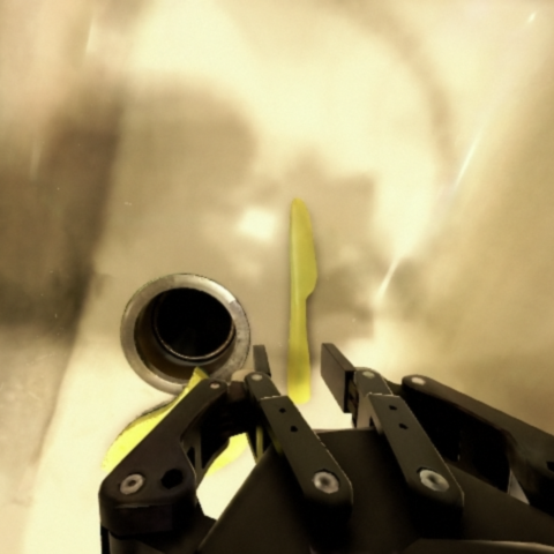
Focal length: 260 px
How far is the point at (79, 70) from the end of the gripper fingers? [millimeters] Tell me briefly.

Estimated at 250 millimeters.

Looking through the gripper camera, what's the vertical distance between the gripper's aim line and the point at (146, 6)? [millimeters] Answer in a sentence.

It's 235 millimeters up.

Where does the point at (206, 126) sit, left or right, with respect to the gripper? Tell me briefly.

Left for the point at (206, 126).

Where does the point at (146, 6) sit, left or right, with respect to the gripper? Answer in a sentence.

It's left for the point at (146, 6).

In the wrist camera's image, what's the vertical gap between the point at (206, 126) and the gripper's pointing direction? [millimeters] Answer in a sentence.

Go 159 millimeters up.

